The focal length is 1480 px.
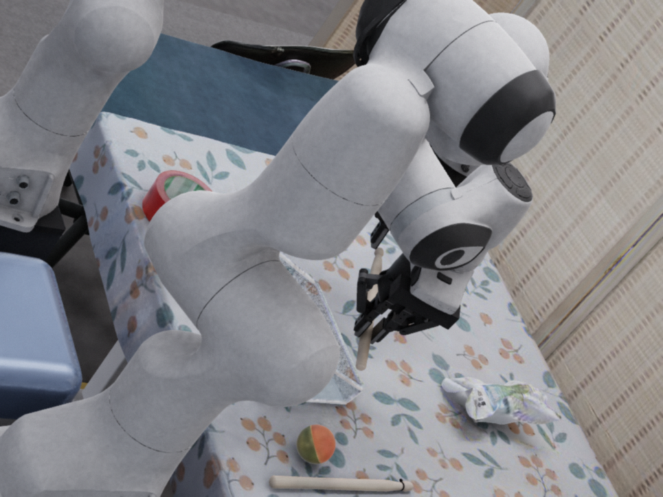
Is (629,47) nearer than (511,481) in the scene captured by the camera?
No

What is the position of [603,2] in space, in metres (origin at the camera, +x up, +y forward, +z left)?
(0.418, 2.522, -0.462)

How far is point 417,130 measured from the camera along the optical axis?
136.1 cm

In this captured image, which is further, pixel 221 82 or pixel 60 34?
pixel 221 82

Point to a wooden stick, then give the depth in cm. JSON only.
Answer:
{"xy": [303, 483], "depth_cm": 187.6}

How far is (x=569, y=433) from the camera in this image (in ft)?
7.572

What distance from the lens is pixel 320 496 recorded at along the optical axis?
1.897 m

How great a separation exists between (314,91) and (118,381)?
3.775 feet

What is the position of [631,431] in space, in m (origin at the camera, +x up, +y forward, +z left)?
(-0.303, 2.457, -0.497)

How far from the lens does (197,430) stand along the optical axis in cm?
158.2

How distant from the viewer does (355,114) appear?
1347mm

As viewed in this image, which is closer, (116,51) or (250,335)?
(250,335)

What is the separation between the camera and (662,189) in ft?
7.944

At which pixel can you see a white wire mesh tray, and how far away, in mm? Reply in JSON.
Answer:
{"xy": [338, 393], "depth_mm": 2024}

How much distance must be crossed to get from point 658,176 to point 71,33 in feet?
3.571

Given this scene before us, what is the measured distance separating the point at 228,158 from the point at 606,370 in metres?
0.734

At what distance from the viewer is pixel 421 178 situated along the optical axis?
1.764 meters

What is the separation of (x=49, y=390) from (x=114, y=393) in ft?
0.624

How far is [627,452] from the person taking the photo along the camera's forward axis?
8.079 feet
